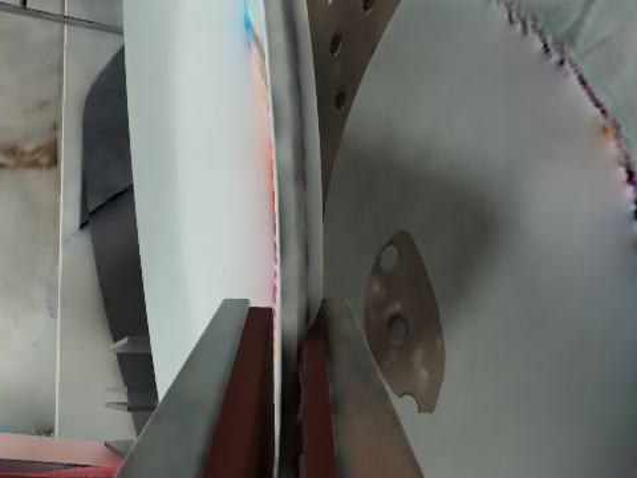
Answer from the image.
Shift needed to aim at the thin red slab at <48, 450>, excluding any forward motion?
A. 5.1in to the right and 5.3in down
B. 5.1in to the left and 5.3in up
C. 5.1in to the left and 5.3in down
D. 5.1in to the right and 5.3in up
Answer: C
Determine whether the brown perforated mat at <418, 347> is within 7.7in of the end-effector fingertips.
A. Yes
B. No
Answer: A
How far must you still advance to be level with the thin red slab?
A. 4.6in
B. 2.8in
C. 7.7in
Answer: C
